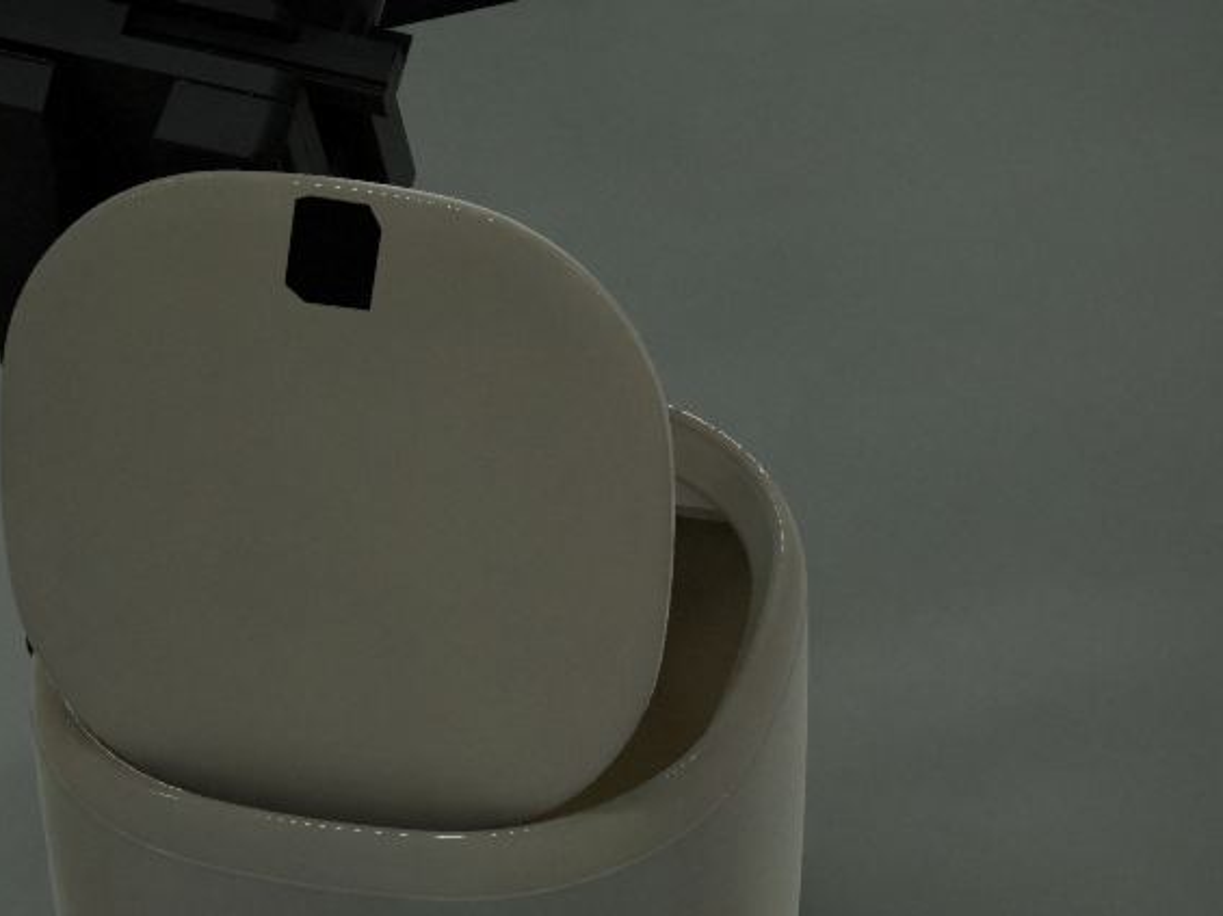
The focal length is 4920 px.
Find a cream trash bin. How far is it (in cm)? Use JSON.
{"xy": [550, 730], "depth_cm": 80.7}
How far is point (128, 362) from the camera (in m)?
0.80
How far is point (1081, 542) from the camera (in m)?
1.12
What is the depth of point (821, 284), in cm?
120.5
